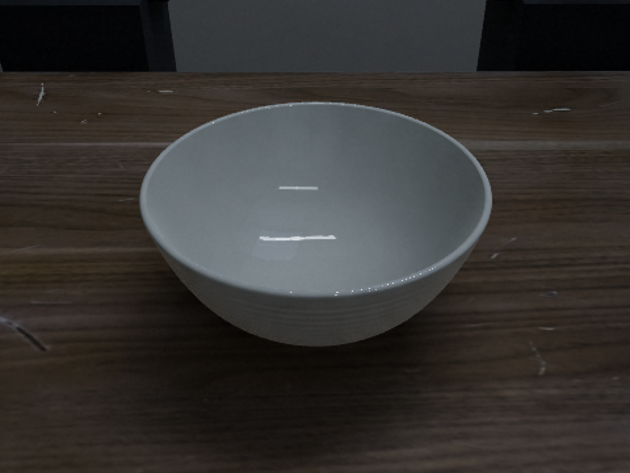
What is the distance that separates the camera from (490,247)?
0.356 metres

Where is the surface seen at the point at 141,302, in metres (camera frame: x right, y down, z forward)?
(-0.080, 0.031, 0.325)

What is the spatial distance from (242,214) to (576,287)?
164mm

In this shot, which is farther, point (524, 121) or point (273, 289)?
point (524, 121)

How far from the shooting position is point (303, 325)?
0.245m

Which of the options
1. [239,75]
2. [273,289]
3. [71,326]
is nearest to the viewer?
[273,289]

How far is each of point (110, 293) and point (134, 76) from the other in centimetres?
24.2

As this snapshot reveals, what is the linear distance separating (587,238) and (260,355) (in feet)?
0.603

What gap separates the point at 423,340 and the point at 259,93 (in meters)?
0.258

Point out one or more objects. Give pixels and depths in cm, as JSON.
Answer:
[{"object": "white bowl", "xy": [332, 247], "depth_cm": 33.7}]

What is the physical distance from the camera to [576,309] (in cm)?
31.9

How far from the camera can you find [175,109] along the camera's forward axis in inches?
18.85

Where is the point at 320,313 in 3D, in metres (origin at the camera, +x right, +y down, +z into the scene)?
(0.002, 0.026, 0.237)

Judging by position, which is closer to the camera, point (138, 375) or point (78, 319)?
point (138, 375)

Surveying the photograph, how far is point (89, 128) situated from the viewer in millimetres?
458

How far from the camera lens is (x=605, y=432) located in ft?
0.867

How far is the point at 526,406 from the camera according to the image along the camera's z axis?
0.902 feet

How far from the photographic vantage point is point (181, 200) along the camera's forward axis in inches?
12.15
